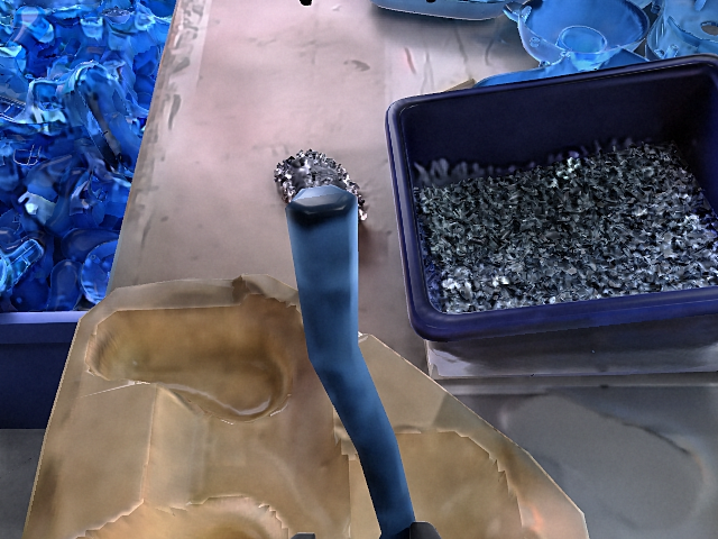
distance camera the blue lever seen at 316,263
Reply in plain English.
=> The range from the camera to the blue lever seen at 316,263 is 0.071 m.
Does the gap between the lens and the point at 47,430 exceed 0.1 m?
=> Yes.
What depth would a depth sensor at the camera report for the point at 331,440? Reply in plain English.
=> The camera sees the point at 331,440 at a depth of 0.273 m.
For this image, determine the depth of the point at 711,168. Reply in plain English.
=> The z-distance from the camera to the point at 711,168 is 0.365 m.
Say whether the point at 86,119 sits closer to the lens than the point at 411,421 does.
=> No.
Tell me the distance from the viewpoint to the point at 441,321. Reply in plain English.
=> The scene depth at the point at 441,321 is 0.290 m.
